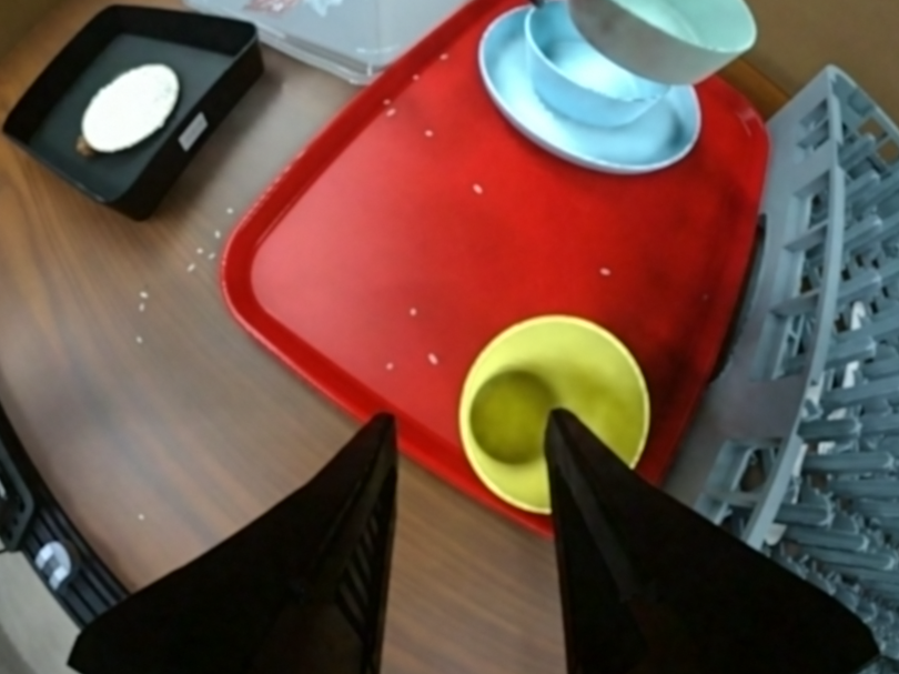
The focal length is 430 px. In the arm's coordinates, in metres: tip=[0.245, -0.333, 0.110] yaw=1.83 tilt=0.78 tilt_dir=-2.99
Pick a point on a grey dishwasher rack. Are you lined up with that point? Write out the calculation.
Grey dishwasher rack: pixel (868, 195)
Spot straight below the gripper: (444, 425)
Gap right in the picture: about 0.406 m
Gap up in the picture: about 0.161 m
Picture right, in the arm's axes = (cos(yaw), sin(yaw)) = (cos(1.83), sin(1.83)) = (-0.256, 0.967)
Picture up, in the arm's axes = (-sin(yaw), cos(yaw)) = (-0.967, -0.256)
Move = gap right * picture right + gap up * picture up = 0.406 * (-0.256, 0.967) + 0.161 * (-0.967, -0.256) = (-0.260, 0.351) m
Target = tip + move = (0.245, -0.333) + (-0.260, 0.351) = (-0.015, 0.018) m
Distance to move = sqrt((-0.260)^2 + 0.351^2) = 0.437 m
Lined up (within 0.02 m)? 0.437 >= 0.02, so no
